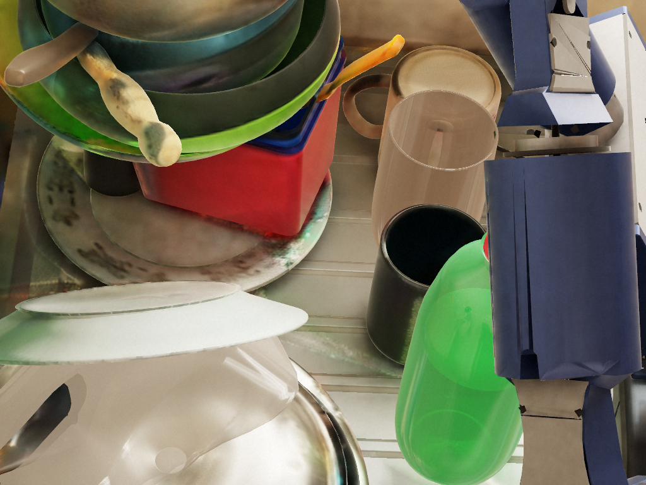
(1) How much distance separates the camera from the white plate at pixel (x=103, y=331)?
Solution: roughly 91.7 cm
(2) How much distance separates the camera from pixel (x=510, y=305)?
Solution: roughly 60.7 cm
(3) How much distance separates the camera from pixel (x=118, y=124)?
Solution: roughly 97.9 cm
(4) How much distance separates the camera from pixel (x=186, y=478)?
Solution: roughly 89.3 cm
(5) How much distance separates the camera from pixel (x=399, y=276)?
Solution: roughly 103.9 cm
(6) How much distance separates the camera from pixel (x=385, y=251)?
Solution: roughly 105.0 cm
